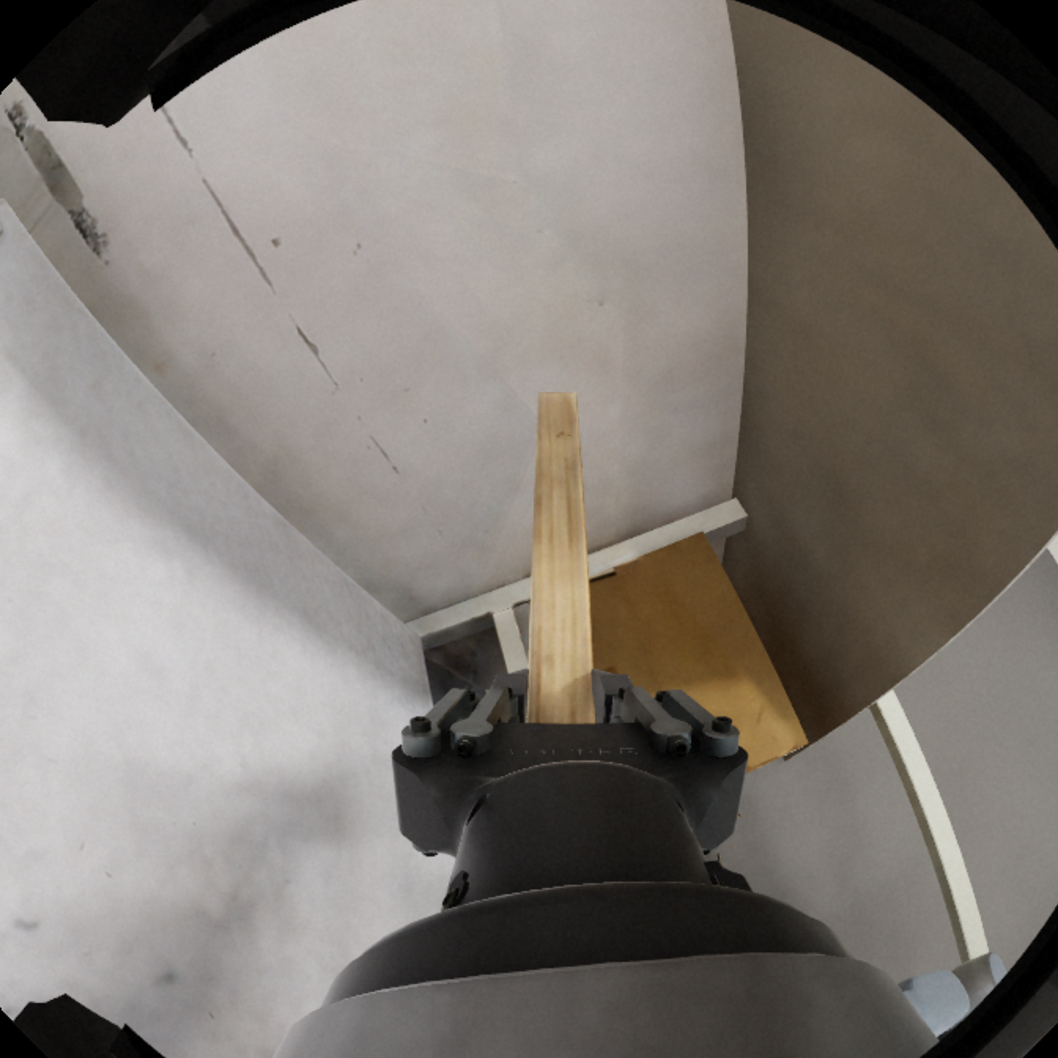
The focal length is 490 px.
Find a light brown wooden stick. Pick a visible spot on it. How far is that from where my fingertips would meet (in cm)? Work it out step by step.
Where the fingertips would meet: pixel (559, 675), depth ≈ 22.9 cm
Light brown wooden stick: pixel (565, 643), depth ≈ 23.9 cm
Forward = object depth - fingertip depth = 23.9 - 22.9 = 1.0 cm
Right of the fingertips ≈ 0.3 cm
Down from the fingertips ≈ -1.4 cm
Total distance = √(forward² + right² + down²) = √(1.0² + 0.3² + (-1.4)²) = 1.7 cm
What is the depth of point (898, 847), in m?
0.81
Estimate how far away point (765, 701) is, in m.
0.64
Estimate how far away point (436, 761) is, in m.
0.11
